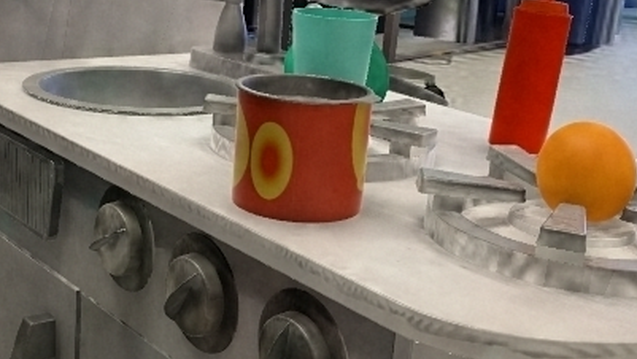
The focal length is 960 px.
<question>Compare the depth of the point at (110, 235) and the orange ball at (590, 183); which is closer to the camera?</question>
<answer>The orange ball at (590, 183).</answer>
<question>Is the point at (153, 26) more remote from the camera than the tin can at (291, 153)? (Y/N)</question>
<answer>Y.</answer>
<question>Camera-to-grey sink bowl at (142, 94) range? I need it in mm.</question>
<answer>760 millimetres.</answer>
<question>Estimate how far from the lens the point at (105, 212) is. I need it in mm.</question>
<answer>517 millimetres.</answer>
